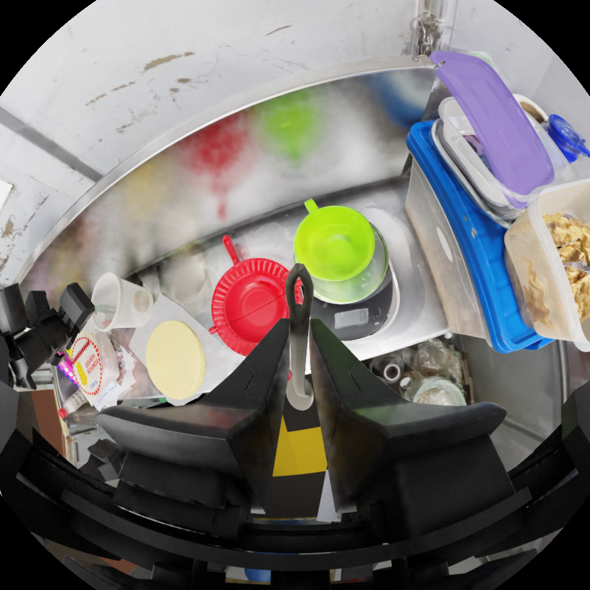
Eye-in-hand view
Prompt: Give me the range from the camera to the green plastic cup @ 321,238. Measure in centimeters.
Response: 37.6 centimeters

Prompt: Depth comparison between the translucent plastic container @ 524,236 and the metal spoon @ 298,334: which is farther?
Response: the translucent plastic container

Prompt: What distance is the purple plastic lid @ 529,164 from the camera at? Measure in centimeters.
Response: 15.1 centimeters

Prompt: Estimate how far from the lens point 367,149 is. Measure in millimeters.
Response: 290 millimeters

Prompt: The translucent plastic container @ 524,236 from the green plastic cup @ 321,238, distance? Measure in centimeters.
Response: 28.4 centimeters

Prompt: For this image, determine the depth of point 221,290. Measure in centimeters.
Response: 41.5 centimeters

